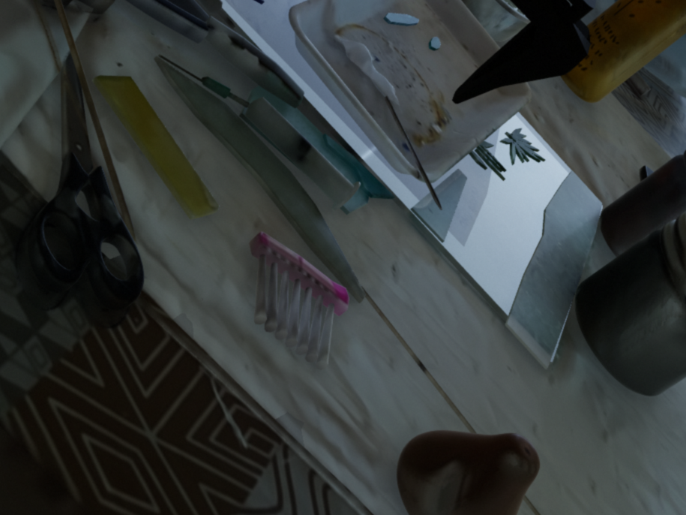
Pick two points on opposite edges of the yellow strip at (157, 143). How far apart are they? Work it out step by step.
Actual span: about 9.6 cm
Edges: (109, 75), (207, 215)
Span in the image = sqrt((207 - 109)^2 + (215 - 75)^2) = 171 px
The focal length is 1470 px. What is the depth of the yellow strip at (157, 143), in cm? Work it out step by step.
Distance from the camera = focal length * actual span / span in the image = 1470 * 9.6 / 171 = 82.5 cm
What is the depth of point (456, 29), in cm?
120.8
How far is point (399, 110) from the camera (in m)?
1.04
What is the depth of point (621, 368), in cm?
105.6
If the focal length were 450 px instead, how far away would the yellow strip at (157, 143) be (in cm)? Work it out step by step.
Distance from the camera = focal length * actual span / span in the image = 450 * 9.6 / 171 = 25.3 cm
